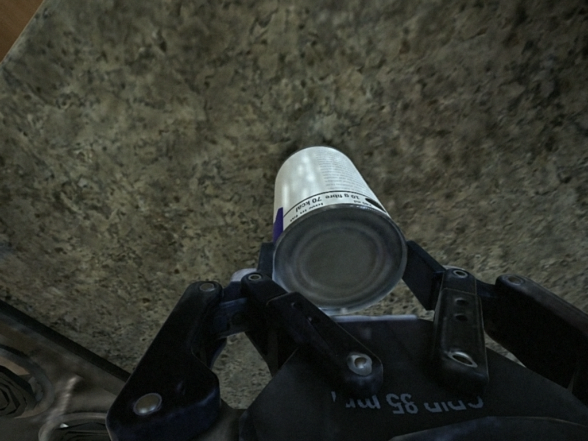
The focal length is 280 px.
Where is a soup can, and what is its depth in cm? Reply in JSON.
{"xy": [312, 224], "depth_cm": 14.4}
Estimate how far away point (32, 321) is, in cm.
35.3
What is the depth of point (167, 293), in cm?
33.8
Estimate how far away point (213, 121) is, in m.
0.242
